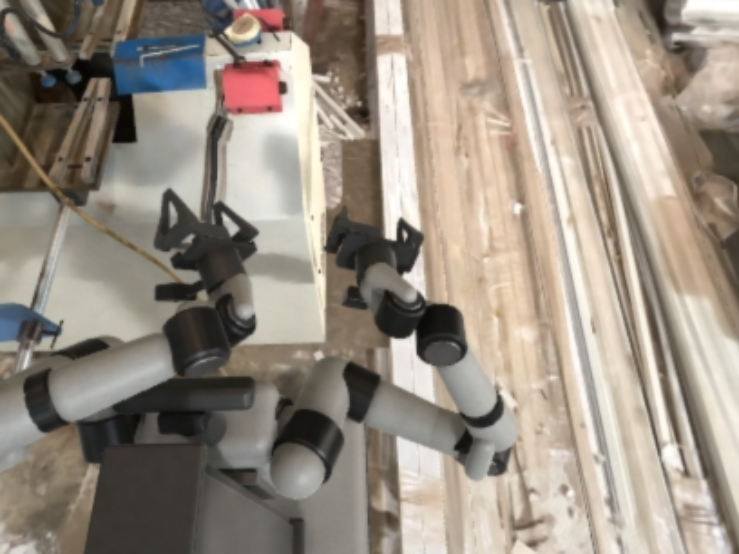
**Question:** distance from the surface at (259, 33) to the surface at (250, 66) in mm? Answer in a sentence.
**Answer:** They're about 65 mm apart.

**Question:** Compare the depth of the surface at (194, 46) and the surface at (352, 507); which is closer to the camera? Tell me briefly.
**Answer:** the surface at (194, 46)

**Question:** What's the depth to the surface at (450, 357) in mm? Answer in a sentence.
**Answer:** It's 727 mm away.

